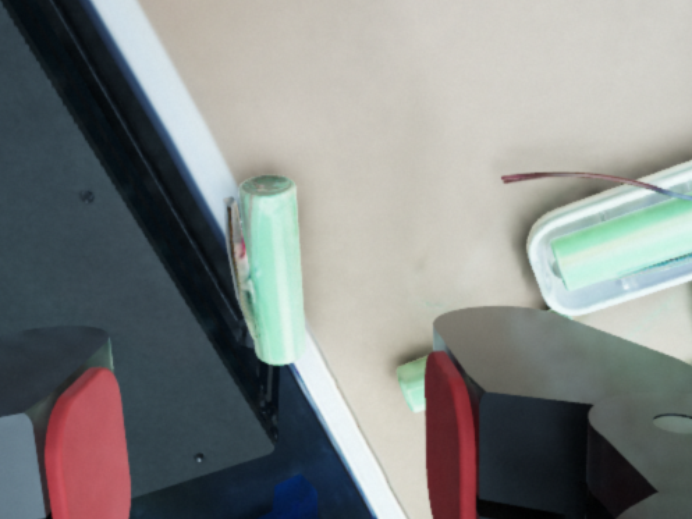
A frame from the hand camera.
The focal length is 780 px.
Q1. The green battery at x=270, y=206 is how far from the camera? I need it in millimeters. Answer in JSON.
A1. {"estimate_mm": 181}

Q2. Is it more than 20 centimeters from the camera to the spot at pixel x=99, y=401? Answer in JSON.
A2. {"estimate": false}

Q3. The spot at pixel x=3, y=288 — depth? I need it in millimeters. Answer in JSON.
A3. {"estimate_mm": 531}

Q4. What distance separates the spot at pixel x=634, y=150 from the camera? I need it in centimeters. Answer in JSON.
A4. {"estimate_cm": 19.4}

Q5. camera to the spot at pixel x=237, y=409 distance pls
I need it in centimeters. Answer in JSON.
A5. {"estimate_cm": 59.7}

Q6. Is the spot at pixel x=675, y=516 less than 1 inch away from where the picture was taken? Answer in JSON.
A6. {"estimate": false}

